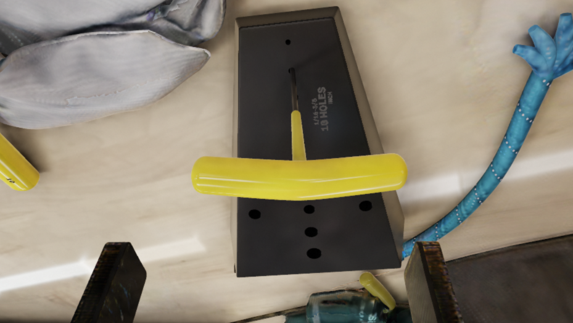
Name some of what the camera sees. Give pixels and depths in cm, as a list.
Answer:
- yellow hex key (267, 183): 13.3 cm

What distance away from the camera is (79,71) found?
0.191 m

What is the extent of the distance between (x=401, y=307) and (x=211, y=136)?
0.309 metres

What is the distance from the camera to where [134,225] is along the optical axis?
343 mm

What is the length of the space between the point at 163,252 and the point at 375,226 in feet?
0.703

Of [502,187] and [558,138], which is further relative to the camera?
[502,187]

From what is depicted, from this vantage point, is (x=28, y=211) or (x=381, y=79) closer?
(x=381, y=79)

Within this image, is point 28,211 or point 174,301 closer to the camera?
point 28,211

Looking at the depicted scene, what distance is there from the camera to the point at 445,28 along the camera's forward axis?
20.9cm

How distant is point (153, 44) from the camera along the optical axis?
0.184 meters

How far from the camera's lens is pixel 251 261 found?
0.970ft

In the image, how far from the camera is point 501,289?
335 mm

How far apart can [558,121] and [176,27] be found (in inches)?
9.83

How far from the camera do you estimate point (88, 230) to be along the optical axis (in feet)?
1.148

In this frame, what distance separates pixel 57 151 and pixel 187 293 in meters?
0.223

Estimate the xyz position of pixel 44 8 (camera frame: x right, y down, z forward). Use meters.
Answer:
(-0.111, -0.070, 0.178)

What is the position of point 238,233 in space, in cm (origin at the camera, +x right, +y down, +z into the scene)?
(-3.5, 5.2, 27.9)

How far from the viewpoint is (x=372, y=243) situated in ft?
0.915
